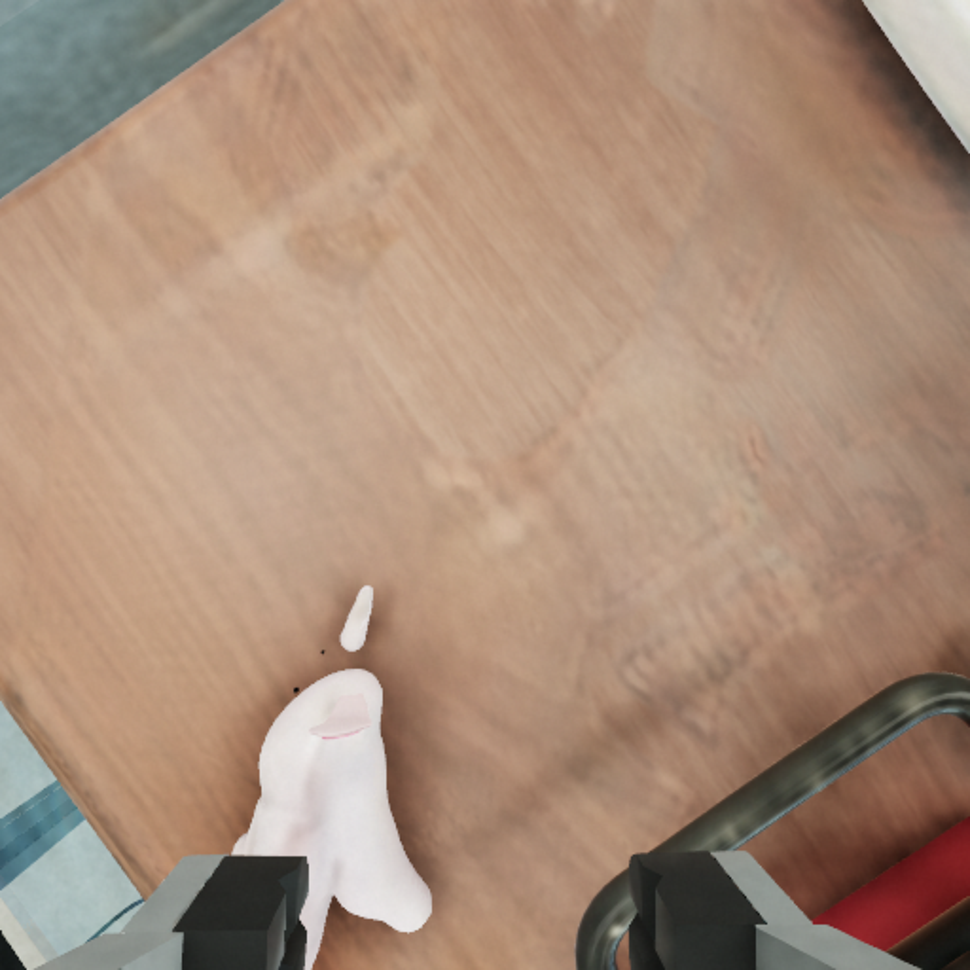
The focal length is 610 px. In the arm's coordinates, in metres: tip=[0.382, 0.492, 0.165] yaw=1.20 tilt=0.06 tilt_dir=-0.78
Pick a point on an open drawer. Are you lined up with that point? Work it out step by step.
Open drawer: pixel (766, 792)
Spot straight below the gripper: (471, 701)
Error right in the image ≈ 0.057 m
Error up in the image ≈ -0.003 m
Image right, in the arm's axes = (cos(yaw), sin(yaw)) = (cos(1.20), sin(1.20)) = (0.362, 0.932)
Image up, in the arm's axes = (-sin(yaw), cos(yaw)) = (-0.932, 0.362)
Move = error right × image right + error up × image up = 0.057 × (0.362, 0.932) + (-0.003) × (-0.932, 0.362) = (0.023, 0.052) m
Target = tip + move = (0.382, 0.492) + (0.023, 0.052) = (0.405, 0.544) m
Length of the move = √(0.023² + 0.052²) = 0.057 m
Lined up (within 0.02 m)? 0.057 ≥ 0.02, so no
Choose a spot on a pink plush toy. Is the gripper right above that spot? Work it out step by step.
Pink plush toy: pixel (324, 825)
Spot straight below the gripper: (471, 701)
Error right in the image ≈ -0.033 m
Error up in the image ≈ -0.023 m
Image right, in the arm's axes = (cos(yaw), sin(yaw)) = (cos(1.20), sin(1.20)) = (0.362, 0.932)
Image up, in the arm's axes = (-sin(yaw), cos(yaw)) = (-0.932, 0.362)
Move = error right × image right + error up × image up = -0.033 × (0.362, 0.932) + (-0.023) × (-0.932, 0.362) = (0.009, -0.039) m
Target = tip + move = (0.382, 0.492) + (0.009, -0.039) = (0.391, 0.453) m
Length of the move = √(0.009² + (-0.039)²) = 0.040 m
Lined up (within 0.02 m)? 0.040 ≥ 0.02, so no
